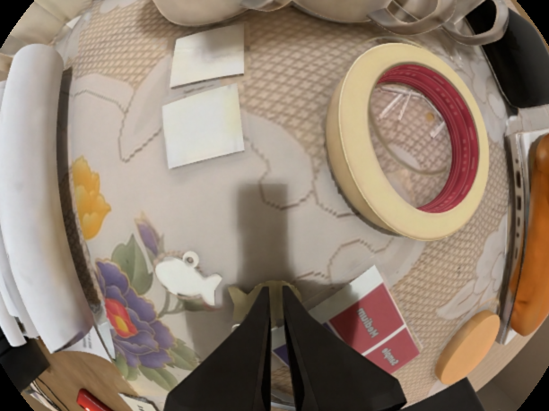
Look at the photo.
what is the distance from camera to the white fish tag at [183, 285] minus the distance to the masking tape roll at [352, 113]
I need it in centimeters. Answer in a sentence. Answer: The white fish tag at [183, 285] sits 2.9cm further back.
Give me the range from the camera to the small white square at [217, 129]. I need it in centimeters. Tell me briefly. Answer: 10.6cm.
What's the depth of the white paper roll at [28, 217] in this frame? I need it in centimeters. Answer in a sentence. Answer: The depth is 7.0cm.
From the viewpoint of this shot, is pixel [347, 304] under 7.1cm away? Answer: no
Pixel [409, 79] — depth? I need it in centimeters. Tell me briefly. Answer: Roughly 10.0cm from the viewpoint.
Does pixel [468, 328] lie beyond 5cm of the camera? Answer: yes
Looking at this photo, what's the depth of pixel [455, 211]? I need it in centimeters. Tell me briefly. Answer: Close to 9.0cm.
